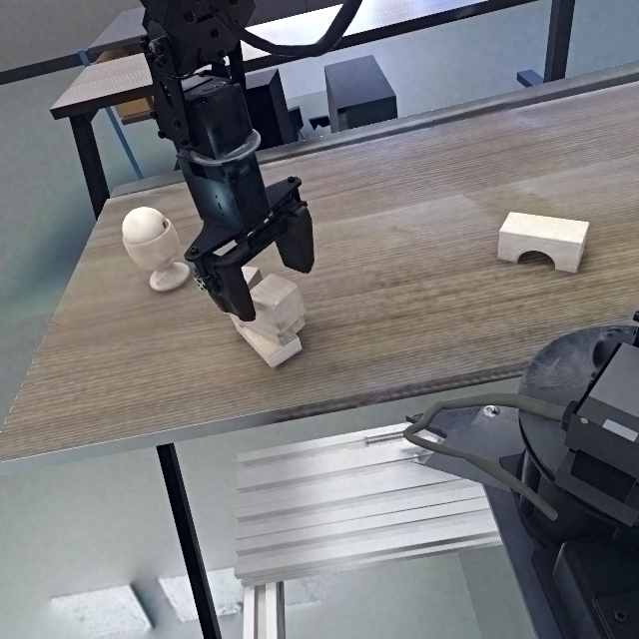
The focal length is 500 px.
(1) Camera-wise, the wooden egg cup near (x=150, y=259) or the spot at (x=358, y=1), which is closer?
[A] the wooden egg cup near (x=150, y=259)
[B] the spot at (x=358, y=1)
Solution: B
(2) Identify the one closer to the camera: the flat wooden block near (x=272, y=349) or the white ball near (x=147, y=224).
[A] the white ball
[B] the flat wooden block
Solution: B
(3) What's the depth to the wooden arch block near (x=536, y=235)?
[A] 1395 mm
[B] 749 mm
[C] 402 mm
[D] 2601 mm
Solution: C
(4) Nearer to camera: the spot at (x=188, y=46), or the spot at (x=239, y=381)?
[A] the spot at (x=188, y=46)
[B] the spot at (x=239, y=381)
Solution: A
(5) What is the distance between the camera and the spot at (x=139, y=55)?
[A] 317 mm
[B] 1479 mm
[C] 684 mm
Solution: C
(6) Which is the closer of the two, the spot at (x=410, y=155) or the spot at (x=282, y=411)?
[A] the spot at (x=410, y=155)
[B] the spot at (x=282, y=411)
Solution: B
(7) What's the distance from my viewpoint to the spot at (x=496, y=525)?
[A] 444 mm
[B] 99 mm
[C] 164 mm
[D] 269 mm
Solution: D
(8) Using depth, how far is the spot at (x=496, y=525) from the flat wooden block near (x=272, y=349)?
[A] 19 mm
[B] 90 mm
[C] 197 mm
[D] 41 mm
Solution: C
